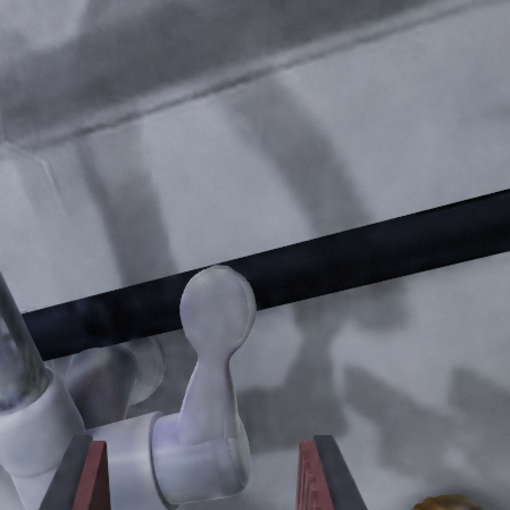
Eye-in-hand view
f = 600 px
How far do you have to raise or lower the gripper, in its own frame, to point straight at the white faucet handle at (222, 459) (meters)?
0.038 down
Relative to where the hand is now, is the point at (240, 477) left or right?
right
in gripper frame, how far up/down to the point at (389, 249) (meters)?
0.011 up
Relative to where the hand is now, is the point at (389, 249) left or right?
right
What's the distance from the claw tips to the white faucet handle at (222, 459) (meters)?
0.066
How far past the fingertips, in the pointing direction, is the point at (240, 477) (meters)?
0.055
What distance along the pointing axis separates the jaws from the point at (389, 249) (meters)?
0.119
